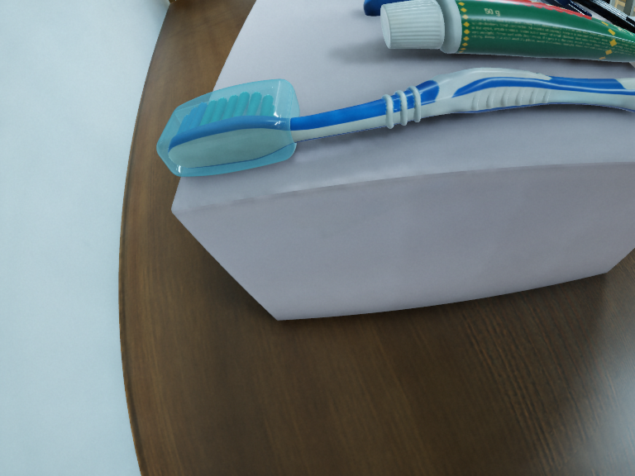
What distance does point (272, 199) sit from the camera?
0.240 feet

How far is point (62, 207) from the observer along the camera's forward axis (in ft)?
0.493

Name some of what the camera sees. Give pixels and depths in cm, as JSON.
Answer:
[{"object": "toothpaste cap", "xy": [424, 27], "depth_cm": 7.7}, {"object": "toothbrush cover", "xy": [244, 133], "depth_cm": 6.5}]

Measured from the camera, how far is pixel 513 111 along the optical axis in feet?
0.234

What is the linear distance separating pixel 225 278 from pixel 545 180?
158mm

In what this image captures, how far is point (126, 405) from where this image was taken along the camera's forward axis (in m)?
0.142

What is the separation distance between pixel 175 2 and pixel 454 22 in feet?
3.127

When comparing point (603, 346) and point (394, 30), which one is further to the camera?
point (603, 346)

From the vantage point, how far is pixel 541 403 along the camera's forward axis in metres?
0.106

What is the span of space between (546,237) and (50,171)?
0.837ft

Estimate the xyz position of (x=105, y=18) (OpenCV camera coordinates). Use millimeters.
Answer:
(-260, -269, 259)

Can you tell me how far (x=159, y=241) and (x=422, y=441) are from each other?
0.639ft

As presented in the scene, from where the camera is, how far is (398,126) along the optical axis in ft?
0.246

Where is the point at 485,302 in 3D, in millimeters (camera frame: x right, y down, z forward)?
(82, 32, 137)

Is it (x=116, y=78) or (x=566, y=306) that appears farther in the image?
(x=116, y=78)

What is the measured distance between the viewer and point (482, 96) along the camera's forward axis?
0.065 meters

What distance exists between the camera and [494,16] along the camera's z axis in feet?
0.231
